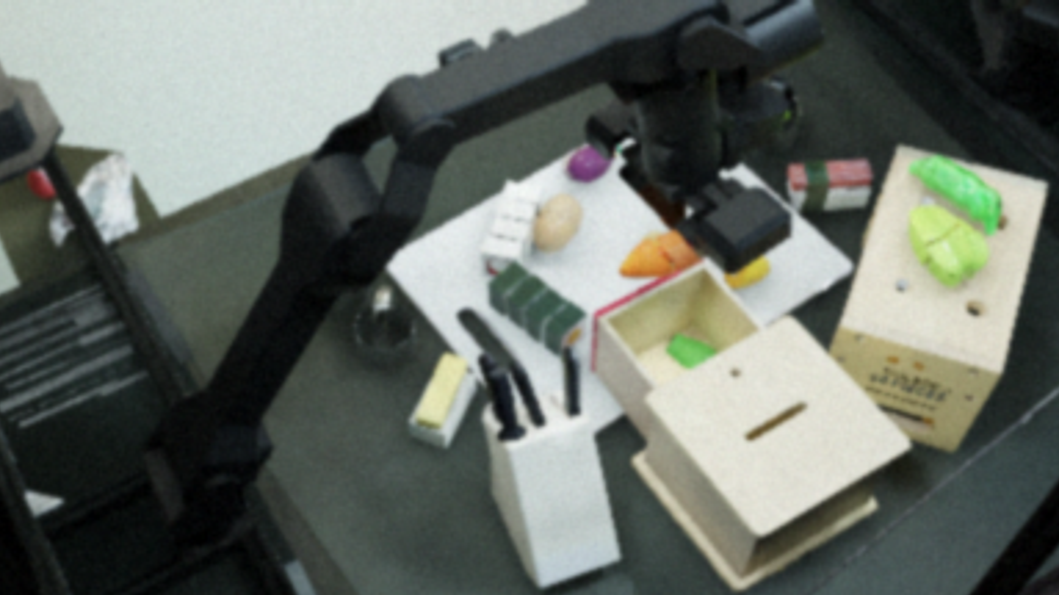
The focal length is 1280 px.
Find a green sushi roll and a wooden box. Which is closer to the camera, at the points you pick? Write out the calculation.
Green sushi roll: at (518, 311), depth ≈ 118.7 cm
Wooden box: at (772, 480), depth ≈ 99.5 cm
Compare the depths: 99.5 < 118.7
Answer: wooden box
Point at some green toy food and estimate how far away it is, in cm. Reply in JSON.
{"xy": [938, 222], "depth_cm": 104.4}
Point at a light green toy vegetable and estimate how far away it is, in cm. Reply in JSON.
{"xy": [958, 264], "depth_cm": 102.7}
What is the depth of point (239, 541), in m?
1.109
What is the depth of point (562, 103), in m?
1.366
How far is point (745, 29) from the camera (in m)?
0.879
